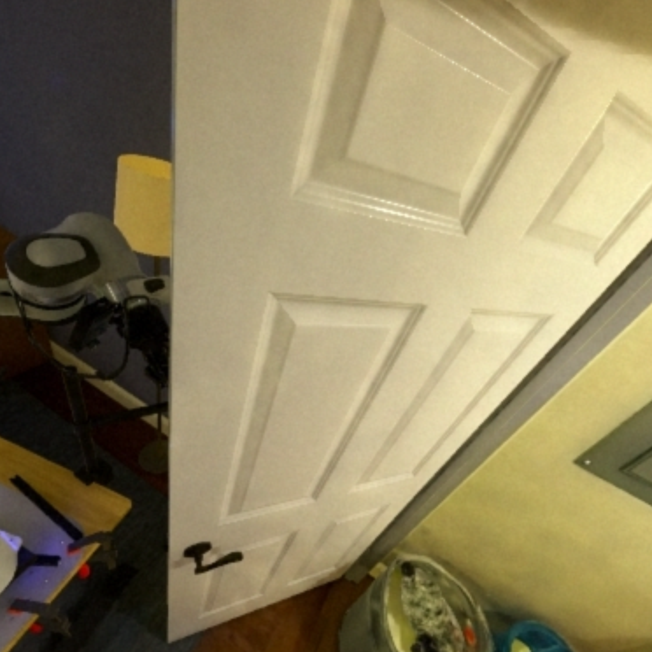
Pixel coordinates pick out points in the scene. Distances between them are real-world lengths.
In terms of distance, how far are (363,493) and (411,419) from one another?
13.53 inches

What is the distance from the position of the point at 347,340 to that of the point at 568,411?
810 millimetres

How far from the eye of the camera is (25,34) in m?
1.266

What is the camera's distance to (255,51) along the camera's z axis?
0.880ft

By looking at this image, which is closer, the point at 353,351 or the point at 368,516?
the point at 353,351

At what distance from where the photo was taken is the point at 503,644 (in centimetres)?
109.8

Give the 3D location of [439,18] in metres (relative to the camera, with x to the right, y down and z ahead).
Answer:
(0.094, -0.249, 0.308)

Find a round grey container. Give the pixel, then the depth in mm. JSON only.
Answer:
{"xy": [386, 645], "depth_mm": 1022}

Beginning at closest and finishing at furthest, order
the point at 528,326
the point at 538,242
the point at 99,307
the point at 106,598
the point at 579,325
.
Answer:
the point at 99,307 → the point at 538,242 → the point at 528,326 → the point at 579,325 → the point at 106,598

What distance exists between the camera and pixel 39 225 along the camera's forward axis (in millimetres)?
1670

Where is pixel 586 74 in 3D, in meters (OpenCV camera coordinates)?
(0.273, -0.257, 0.380)

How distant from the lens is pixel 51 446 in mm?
1685

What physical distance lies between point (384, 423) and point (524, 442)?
1.993 ft

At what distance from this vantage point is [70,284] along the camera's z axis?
1.711ft

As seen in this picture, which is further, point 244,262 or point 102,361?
point 102,361

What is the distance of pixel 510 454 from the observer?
1.026 metres

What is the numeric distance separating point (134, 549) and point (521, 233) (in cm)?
188.2

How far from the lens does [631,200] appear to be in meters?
0.537
